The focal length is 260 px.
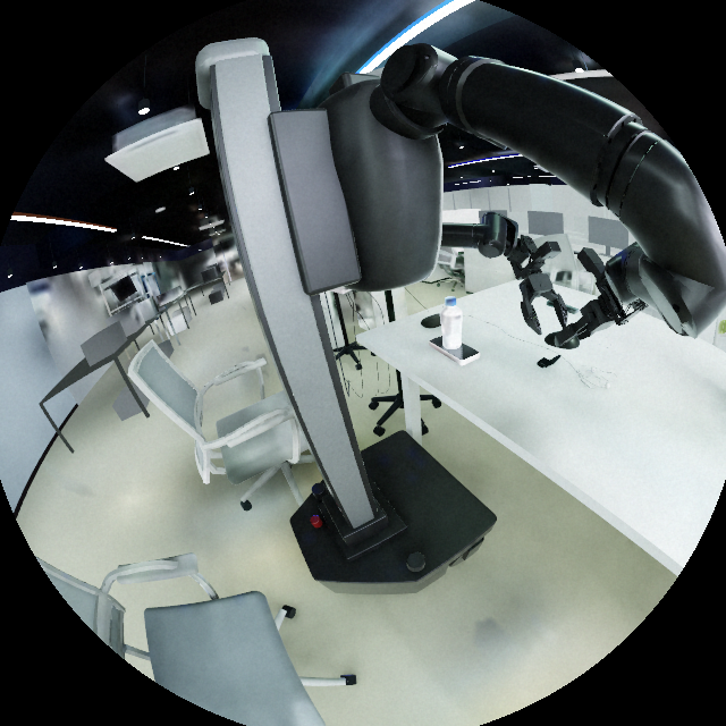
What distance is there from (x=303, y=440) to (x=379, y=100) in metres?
1.054

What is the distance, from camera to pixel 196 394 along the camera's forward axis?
107.5 centimetres

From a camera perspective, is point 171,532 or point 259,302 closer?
point 259,302

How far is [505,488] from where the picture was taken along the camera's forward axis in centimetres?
102.0

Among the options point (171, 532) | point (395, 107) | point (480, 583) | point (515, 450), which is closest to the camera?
point (395, 107)

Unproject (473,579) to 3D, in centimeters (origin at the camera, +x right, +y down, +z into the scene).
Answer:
(42.3, 82.7, 70.0)

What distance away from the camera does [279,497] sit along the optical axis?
120.7 centimetres

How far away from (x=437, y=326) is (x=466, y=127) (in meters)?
0.766

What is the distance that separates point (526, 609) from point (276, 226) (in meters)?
1.311

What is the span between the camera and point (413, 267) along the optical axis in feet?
1.227

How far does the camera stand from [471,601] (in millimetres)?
620

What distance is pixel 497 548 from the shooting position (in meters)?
0.783

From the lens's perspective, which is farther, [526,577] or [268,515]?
[268,515]

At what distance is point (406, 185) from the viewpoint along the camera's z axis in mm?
287

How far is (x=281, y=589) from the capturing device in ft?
2.513

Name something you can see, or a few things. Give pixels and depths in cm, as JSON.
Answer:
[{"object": "water bottle", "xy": [449, 319], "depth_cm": 67.1}, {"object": "phone", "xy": [463, 357], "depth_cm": 67.5}]

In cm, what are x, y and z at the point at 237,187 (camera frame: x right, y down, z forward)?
(-15.9, -22.3, 25.5)

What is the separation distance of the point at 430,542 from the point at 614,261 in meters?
0.837
